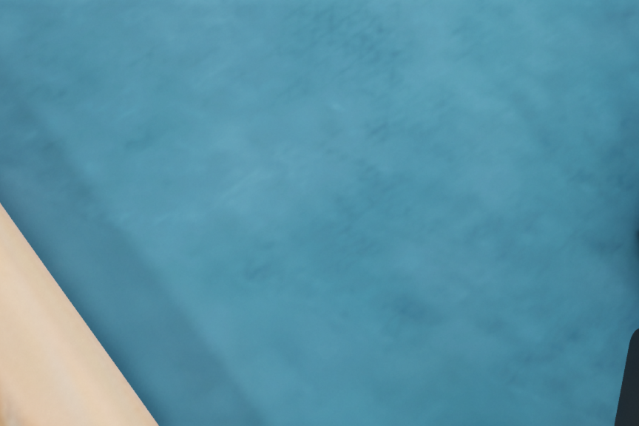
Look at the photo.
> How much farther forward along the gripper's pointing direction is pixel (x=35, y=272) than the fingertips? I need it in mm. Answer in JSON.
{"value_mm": 55}
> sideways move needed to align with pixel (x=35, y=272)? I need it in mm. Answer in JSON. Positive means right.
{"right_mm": -58}
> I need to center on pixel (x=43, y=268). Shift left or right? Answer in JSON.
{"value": "left"}
